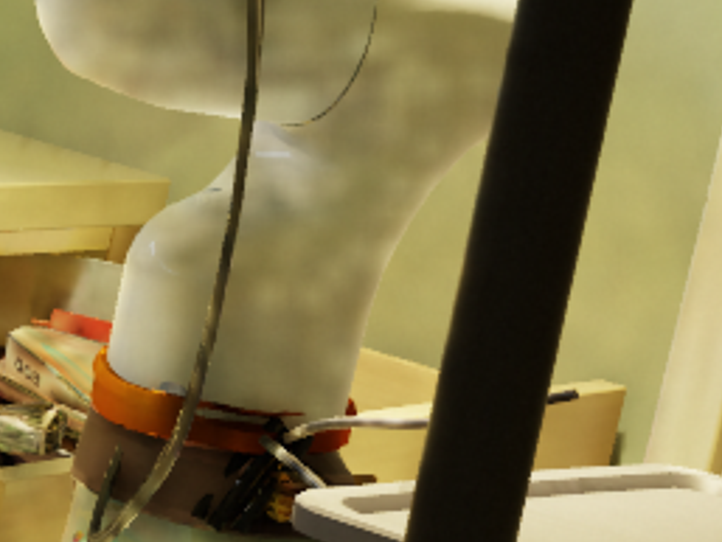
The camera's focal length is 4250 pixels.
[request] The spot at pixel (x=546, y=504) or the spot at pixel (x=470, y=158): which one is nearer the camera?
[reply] spot at pixel (x=546, y=504)
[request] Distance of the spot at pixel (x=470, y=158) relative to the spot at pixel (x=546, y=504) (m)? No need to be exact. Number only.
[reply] 1.1
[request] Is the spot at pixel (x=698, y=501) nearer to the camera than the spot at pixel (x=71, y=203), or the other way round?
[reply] spot at pixel (x=698, y=501)
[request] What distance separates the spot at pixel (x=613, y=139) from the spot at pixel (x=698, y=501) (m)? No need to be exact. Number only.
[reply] 0.9
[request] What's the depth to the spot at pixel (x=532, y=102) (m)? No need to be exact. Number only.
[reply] 1.4
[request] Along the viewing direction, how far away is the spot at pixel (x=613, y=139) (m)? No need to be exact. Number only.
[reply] 2.8
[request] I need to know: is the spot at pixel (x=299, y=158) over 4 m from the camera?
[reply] Nope
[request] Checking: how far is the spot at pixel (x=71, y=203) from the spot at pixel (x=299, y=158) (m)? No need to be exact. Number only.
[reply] 1.0
